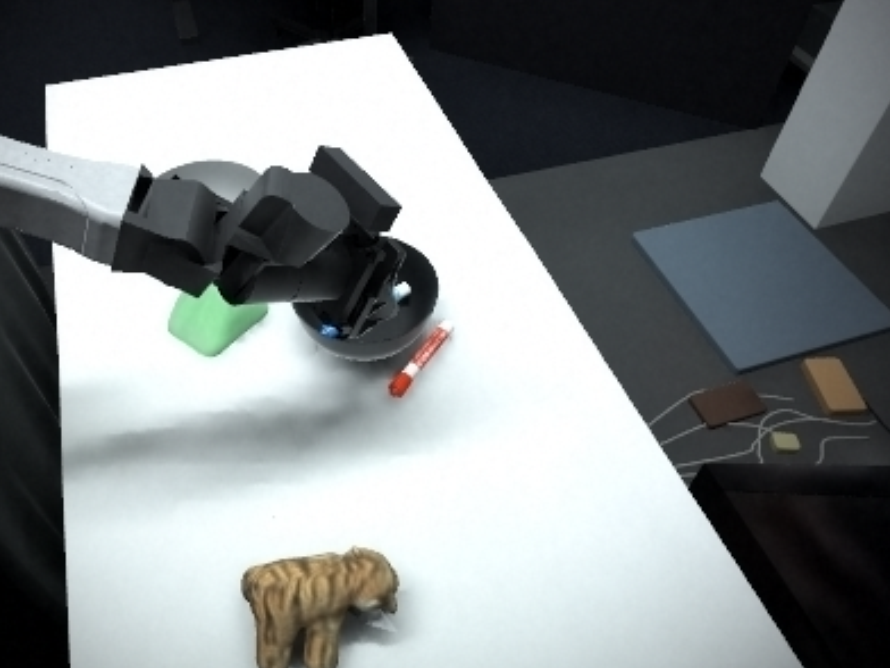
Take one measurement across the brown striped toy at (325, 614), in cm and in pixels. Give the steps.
True size ≈ 11.7 cm
Edges: (256, 627), (397, 601)
Apparent size = √((397 - 256)² + (627 - 601)²) = 143 px
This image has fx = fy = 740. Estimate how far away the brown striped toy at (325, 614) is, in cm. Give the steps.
Depth = focal length · true size / apparent size = 740 · 11.7 / 143 = 60.5 cm
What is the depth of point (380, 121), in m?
1.18
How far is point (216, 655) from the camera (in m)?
0.64
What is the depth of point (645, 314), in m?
1.91
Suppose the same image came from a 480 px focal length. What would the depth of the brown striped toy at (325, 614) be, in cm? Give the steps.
Depth = focal length · true size / apparent size = 480 · 11.7 / 143 = 39.3 cm
